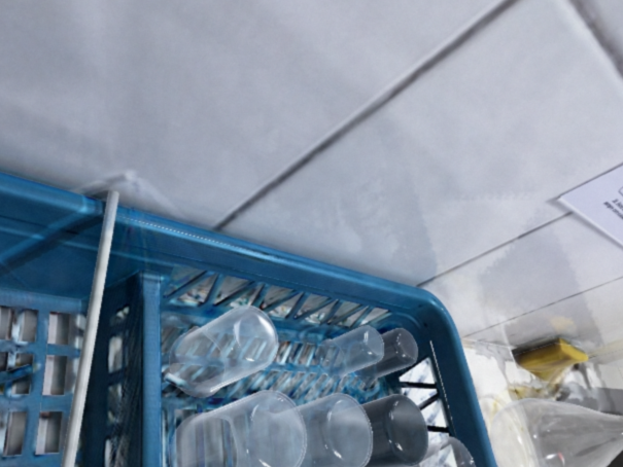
Which one is more in the foreground, the clear beaker at 206,348 or the long thin rod at 105,246?
Answer: The long thin rod is nearer the lens.
For the log: distance between the spot at pixel 152,452 and the yellow sponge at 528,357? No need to be exact.
Answer: approx 22 inches
The spot at pixel 78,393 vs the spot at pixel 181,259: is the first one farther from the camera? Answer yes or no.
Answer: No
depth of the yellow sponge at 528,357
No need to be exact.
Answer: Estimated at 27 inches.
How far away from the viewer does the spot at pixel 25,433 sit? No need to be exact.
Answer: About 10 inches.
What's the distance to the spot at pixel 99,298 from the camera position? No need to be exact.
Answer: Around 9 inches.
Depth of the spot at pixel 601,215 from the viewer? No need to be exact.
Answer: I'd estimate 14 inches.
